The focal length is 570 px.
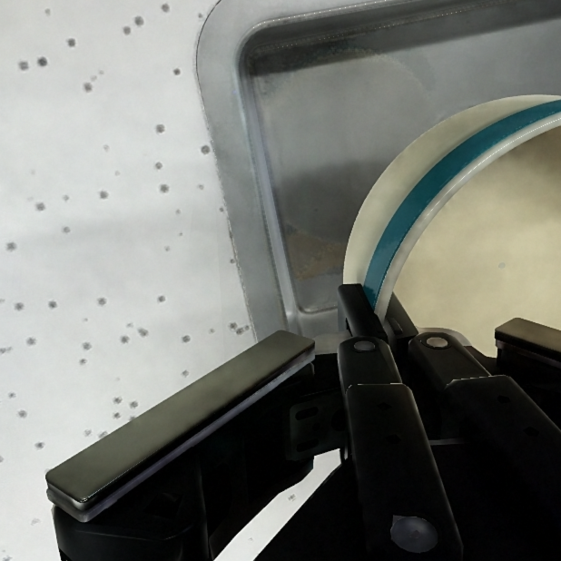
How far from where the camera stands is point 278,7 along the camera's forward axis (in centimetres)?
19.7

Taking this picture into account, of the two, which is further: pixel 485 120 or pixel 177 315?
pixel 177 315

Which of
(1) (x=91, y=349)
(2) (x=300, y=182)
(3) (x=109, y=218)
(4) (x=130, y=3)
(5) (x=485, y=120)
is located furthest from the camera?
(2) (x=300, y=182)

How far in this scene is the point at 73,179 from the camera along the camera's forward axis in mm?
214

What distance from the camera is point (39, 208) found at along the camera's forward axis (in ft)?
0.71

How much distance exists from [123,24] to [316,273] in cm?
16.1

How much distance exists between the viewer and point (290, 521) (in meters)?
0.08

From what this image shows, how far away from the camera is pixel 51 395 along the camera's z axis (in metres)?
0.25

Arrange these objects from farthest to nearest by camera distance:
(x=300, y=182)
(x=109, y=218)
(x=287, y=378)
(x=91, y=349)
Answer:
(x=300, y=182) → (x=91, y=349) → (x=109, y=218) → (x=287, y=378)

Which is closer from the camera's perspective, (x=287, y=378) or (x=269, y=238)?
(x=287, y=378)

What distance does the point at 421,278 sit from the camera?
206 millimetres

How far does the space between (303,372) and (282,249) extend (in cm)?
18.3

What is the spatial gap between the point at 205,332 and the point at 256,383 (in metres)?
0.14

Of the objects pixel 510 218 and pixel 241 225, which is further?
pixel 241 225

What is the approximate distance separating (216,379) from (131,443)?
22 mm

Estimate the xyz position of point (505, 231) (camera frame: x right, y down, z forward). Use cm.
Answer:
(8.0, -1.8, 20.2)

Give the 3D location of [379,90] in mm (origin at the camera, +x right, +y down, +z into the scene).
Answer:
(49, -93, 279)

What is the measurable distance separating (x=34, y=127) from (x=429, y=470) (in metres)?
0.18

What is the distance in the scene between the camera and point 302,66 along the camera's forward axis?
270 mm

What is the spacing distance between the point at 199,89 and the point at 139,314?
0.09 meters

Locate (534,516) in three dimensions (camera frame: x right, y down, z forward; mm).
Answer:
(35, 33, 78)

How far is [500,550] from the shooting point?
0.248 feet

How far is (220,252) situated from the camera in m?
0.23
